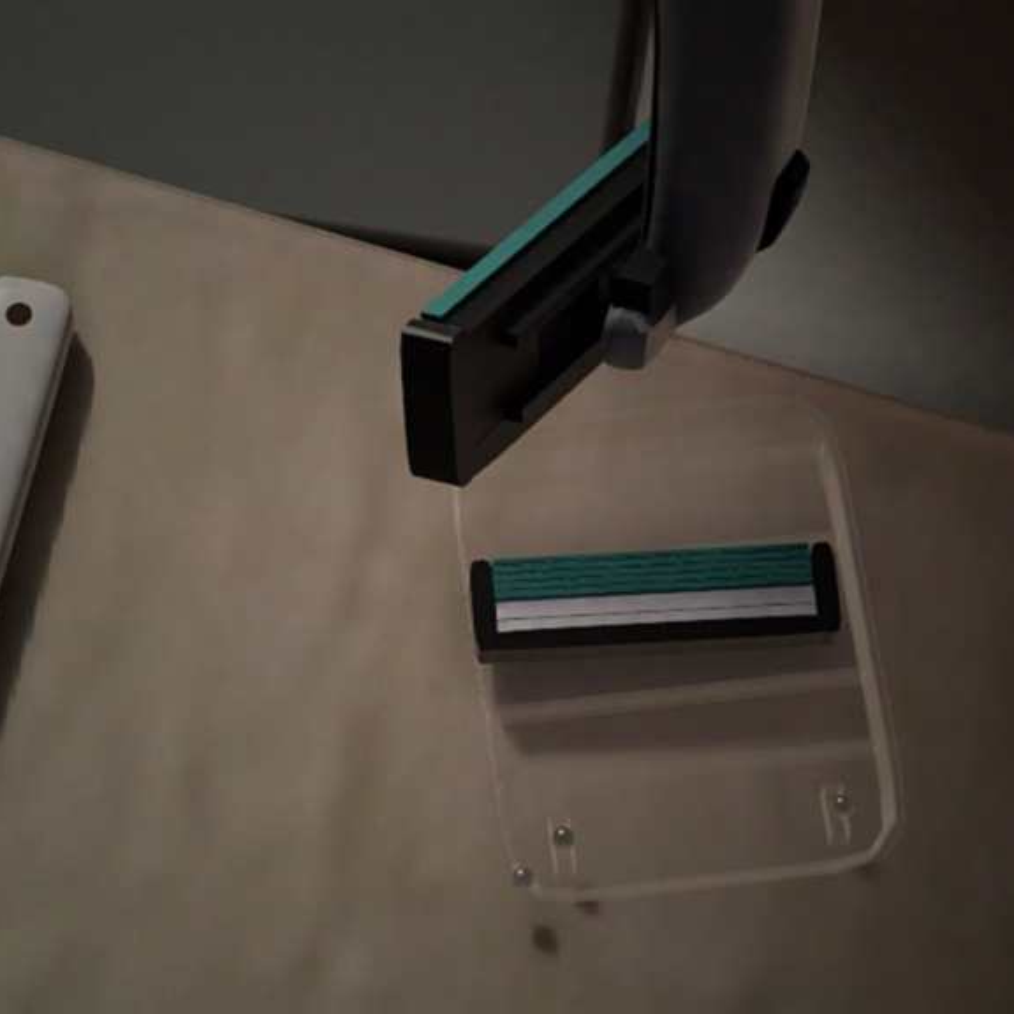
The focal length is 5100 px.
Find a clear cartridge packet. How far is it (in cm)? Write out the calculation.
Location: (726, 719)
Edges: (638, 406), (709, 887)
Size in pixels = √((709 - 638)² + (887 - 406)²) = 486 px
Actual size ≈ 5.6 cm
Distance from the camera = focal length × actual size / size in pixels = 5100 × 5.6 / 486 = 58.8 cm
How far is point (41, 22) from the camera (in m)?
1.057
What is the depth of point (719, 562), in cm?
55.8
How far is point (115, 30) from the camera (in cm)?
105.7
